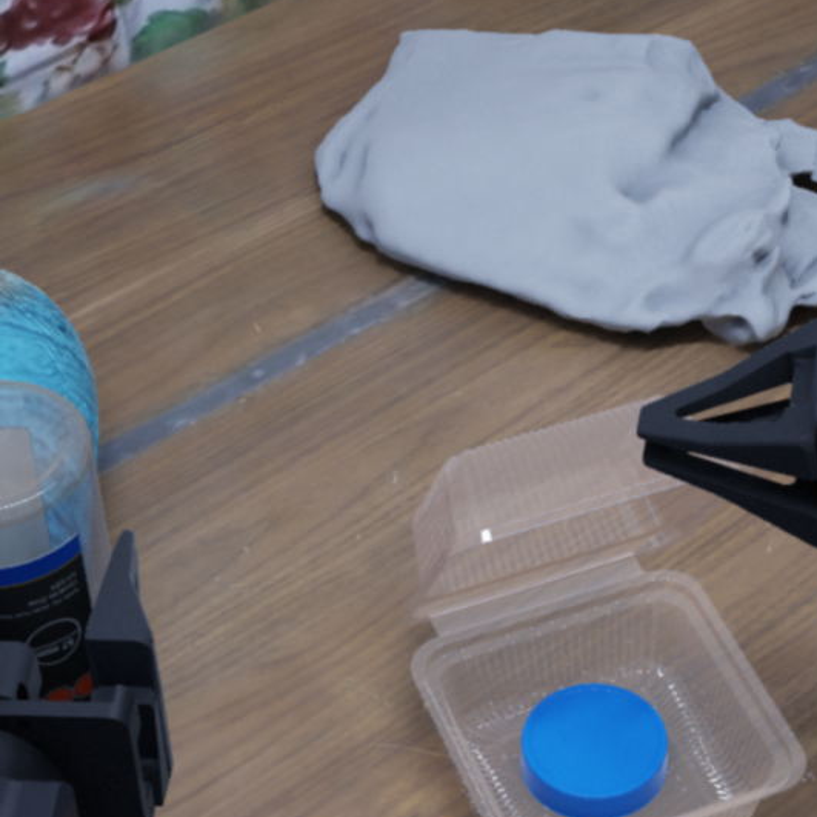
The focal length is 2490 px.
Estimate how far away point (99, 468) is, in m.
1.216
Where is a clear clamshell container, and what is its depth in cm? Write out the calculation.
Position in the image: (497, 603)
Endpoints: (422, 698), (713, 605)
Span in pixels = sqrt((713 - 422)**2 + (698 - 605)**2) = 305 px
Real span ~ 13.6 cm
Depth = focal length * real span / span in pixels = 2490 * 13.6 / 305 = 111.0 cm
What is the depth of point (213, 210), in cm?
136.6
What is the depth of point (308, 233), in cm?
135.2
